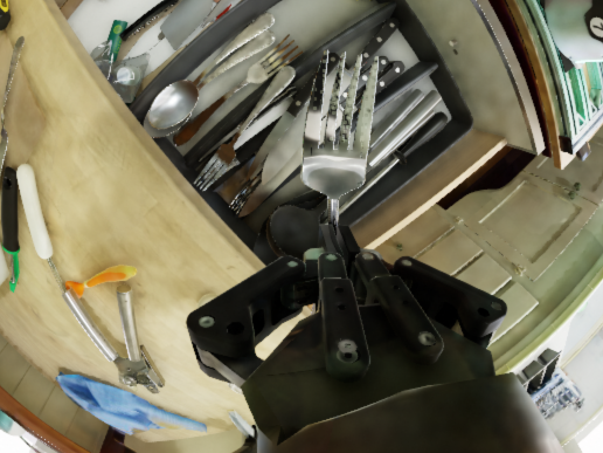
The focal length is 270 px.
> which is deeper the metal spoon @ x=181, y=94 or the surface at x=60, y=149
the metal spoon @ x=181, y=94
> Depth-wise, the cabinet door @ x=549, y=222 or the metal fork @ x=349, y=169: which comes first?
the metal fork
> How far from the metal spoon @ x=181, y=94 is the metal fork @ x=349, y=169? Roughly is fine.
12 inches
